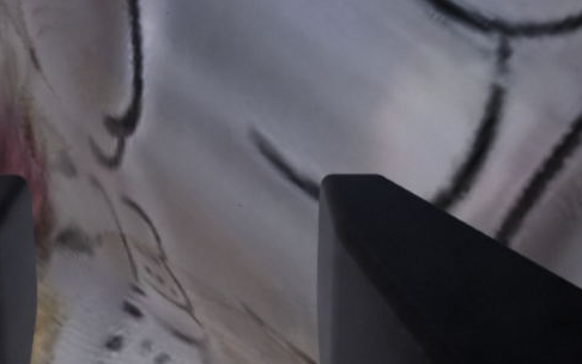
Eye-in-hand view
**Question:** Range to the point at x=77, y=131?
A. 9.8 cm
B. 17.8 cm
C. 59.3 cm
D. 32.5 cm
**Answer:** B

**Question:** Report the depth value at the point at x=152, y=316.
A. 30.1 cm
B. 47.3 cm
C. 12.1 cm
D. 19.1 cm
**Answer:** D

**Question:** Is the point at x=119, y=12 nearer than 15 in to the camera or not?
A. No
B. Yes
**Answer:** B

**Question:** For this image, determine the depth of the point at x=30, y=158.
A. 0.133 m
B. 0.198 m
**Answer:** B

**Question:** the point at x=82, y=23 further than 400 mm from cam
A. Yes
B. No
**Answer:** B

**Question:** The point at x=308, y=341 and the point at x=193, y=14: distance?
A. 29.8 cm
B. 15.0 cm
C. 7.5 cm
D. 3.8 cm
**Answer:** D

